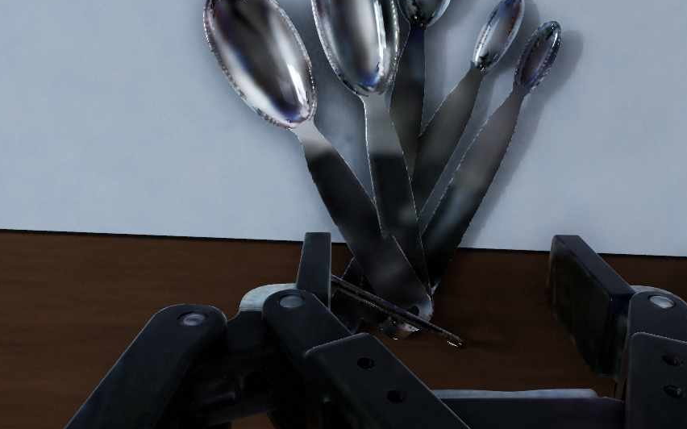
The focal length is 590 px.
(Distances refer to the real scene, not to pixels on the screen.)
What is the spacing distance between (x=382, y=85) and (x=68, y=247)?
111 millimetres

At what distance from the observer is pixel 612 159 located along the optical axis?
0.196 metres

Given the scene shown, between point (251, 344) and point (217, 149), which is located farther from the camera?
point (217, 149)

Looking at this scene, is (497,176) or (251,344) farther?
(497,176)

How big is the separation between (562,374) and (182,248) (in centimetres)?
13.2

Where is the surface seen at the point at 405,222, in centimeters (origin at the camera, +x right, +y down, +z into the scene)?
(2.0, 0.2, 18.5)

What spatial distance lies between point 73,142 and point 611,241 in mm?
179

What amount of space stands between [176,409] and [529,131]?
0.144 meters

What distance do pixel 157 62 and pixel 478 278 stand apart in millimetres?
126

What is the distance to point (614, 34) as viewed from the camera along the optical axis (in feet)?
0.640

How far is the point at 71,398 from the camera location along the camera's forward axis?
19.2 cm

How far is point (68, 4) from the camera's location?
189mm

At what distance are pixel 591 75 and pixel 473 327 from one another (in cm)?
9.4

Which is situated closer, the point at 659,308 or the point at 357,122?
the point at 659,308

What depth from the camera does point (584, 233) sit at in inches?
7.73

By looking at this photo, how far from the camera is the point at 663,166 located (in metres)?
0.197

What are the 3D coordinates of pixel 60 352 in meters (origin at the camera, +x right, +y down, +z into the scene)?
(-0.089, 0.043, 0.191)

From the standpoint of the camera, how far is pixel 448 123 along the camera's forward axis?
190 mm

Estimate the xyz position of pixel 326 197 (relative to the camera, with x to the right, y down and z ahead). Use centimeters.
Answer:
(-0.5, -0.5, 18.4)

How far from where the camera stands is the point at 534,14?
0.637ft

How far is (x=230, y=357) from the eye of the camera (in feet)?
0.371
